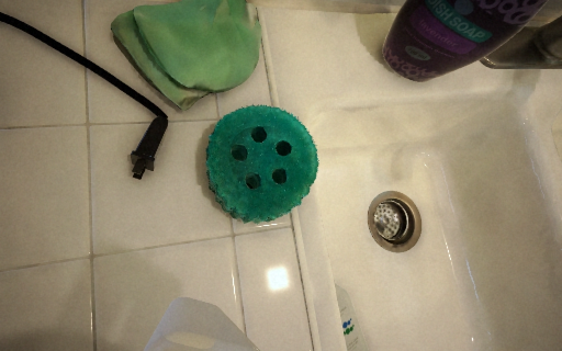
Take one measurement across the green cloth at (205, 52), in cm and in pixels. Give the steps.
Physical size ≈ 12.8 cm
Endpoints: (129, 61), (260, 46)
Size in the image = √((260 − 129)² + (61 − 46)²) = 132 px
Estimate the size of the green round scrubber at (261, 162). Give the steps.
Physical size ≈ 10.0 cm
Endpoints: (252, 104), (271, 220)
Size in the image = √((271 − 252)² + (220 − 104)²) = 118 px
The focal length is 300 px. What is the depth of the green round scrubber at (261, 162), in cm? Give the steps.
Distance = focal length × physical size / size in the image = 300 × 10.0 / 118 = 25.4 cm
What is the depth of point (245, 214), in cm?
23.7
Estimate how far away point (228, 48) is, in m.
0.297
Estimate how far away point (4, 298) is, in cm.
21.5
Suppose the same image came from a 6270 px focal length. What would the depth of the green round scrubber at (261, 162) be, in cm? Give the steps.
Distance = focal length × physical size / size in the image = 6270 × 10.0 / 118 = 531.4 cm
